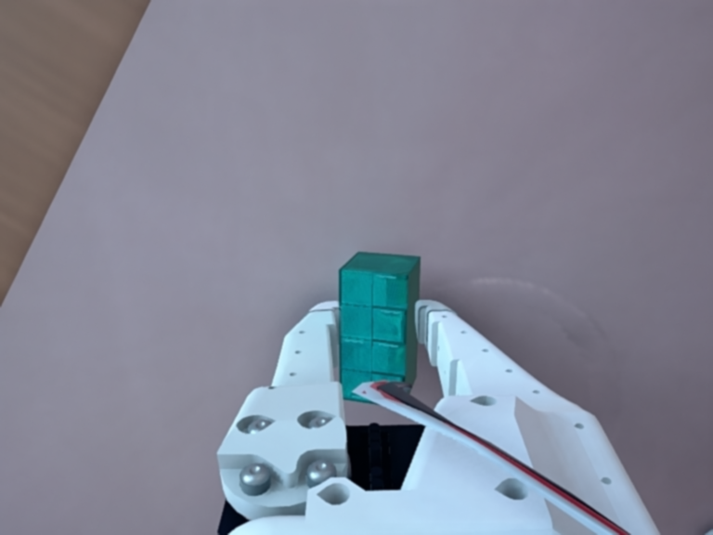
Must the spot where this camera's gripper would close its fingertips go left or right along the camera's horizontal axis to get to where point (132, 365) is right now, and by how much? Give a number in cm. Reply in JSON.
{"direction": "left", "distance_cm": 7.8}

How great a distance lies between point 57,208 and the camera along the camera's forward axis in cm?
17.7

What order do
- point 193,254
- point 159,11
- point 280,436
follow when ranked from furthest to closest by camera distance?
point 193,254
point 159,11
point 280,436

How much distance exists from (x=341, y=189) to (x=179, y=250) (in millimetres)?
54

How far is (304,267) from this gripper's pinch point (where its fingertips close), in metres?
0.025

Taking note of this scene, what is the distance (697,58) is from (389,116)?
87 mm

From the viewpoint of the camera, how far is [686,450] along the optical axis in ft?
0.652

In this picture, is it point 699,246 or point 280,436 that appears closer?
point 280,436

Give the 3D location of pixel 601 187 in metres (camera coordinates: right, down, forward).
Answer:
(0.073, -0.024, 0.173)

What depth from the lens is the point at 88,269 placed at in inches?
7.19

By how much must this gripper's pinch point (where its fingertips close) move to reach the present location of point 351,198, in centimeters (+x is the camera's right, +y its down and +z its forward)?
(-0.6, -3.4, 0.1)

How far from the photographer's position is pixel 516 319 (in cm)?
18.6

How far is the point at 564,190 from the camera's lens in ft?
0.569

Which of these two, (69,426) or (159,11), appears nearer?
(159,11)

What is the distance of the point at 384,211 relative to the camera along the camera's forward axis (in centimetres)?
17.6

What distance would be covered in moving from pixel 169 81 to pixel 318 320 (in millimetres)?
81

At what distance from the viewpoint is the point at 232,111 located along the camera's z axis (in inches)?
6.62

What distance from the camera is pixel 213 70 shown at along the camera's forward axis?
16.5 cm

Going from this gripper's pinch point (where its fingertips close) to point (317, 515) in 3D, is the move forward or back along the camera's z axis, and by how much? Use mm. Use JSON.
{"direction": "back", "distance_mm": 96}

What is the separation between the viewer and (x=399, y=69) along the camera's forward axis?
0.164 meters

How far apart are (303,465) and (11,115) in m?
0.145

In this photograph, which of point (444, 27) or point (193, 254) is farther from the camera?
point (193, 254)

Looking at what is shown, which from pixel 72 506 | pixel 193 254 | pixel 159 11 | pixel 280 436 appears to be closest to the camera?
pixel 280 436

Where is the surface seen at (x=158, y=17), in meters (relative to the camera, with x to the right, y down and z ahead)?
(-0.055, -0.069, 0.161)

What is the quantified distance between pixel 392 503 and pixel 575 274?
0.123 m

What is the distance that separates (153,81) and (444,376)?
11.5 cm

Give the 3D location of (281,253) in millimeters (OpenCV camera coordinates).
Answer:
(-23, -4, 180)
